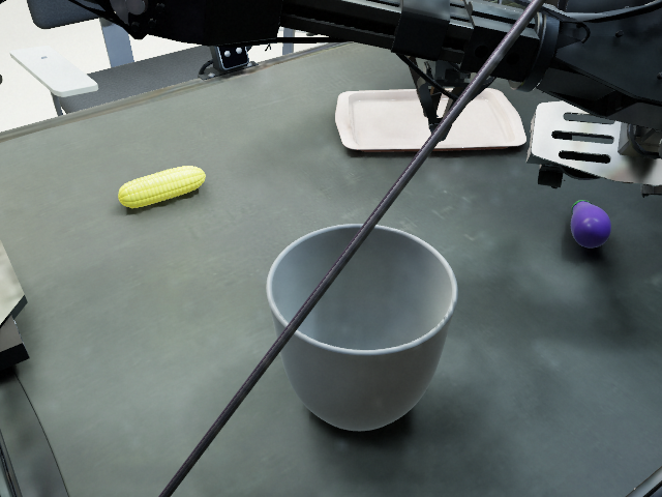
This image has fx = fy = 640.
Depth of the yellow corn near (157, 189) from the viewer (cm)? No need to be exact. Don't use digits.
sixty-six centimetres
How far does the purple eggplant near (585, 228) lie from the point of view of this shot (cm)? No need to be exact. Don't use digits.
fifty-nine centimetres
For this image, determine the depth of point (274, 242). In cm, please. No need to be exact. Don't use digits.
sixty-two centimetres
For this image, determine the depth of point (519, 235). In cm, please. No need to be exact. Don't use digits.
sixty-three centimetres
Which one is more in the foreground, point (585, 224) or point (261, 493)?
point (261, 493)
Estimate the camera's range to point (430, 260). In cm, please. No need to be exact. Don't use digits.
forty-four centimetres
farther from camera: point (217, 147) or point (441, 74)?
point (217, 147)
